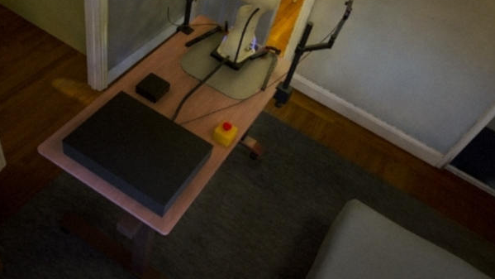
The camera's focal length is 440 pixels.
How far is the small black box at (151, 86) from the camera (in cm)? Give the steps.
True size ≈ 12.1 cm
Edges: (141, 80), (164, 94)
Size in the image = √((164 - 141)² + (94 - 80)²) = 27 px
Distance = focal length × true size / size in the image = 440 × 12.1 / 27 = 197.2 cm
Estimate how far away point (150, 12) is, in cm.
313.2
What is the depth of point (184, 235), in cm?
247.7
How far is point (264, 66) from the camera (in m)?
2.377
